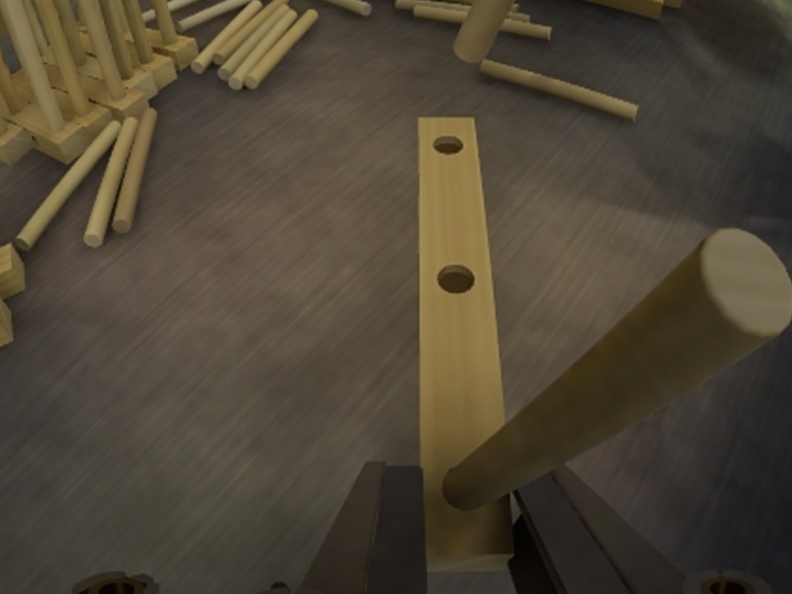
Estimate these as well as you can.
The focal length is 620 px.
How big is the gap between the gripper tips and the finished peg rack at column 118, row 104, in millimeters? Return JSON. Answer: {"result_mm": 298}
How far must the end effector move forward until its tips are level with the loose dowel at column 138, row 161, in millimeters? Return JSON. Answer: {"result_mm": 165}
How do I reposition the tool tip sideways and up or down so it's aimed at the loose dowel at column 138, row 161, in millimeters? Return JSON. Positive means right and down. Answer: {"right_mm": -149, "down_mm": -108}
